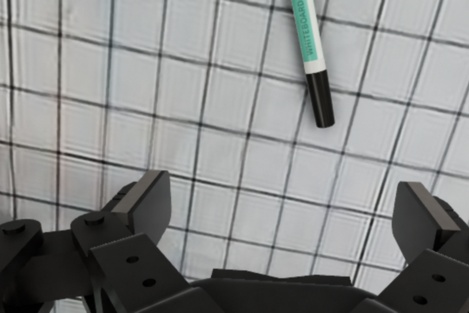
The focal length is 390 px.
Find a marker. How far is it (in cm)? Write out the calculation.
Position in the image: (310, 30)
Endpoints: (298, 37), (319, 33)
Size in pixels = √((319 - 298)² + (37 - 33)²) = 21 px
Real size ≈ 1.4 cm
Distance from the camera = focal length · real size / size in pixels = 390 · 1.4 / 21 = 26.0 cm
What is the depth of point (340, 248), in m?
0.332
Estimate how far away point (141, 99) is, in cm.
30.1
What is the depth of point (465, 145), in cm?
29.8
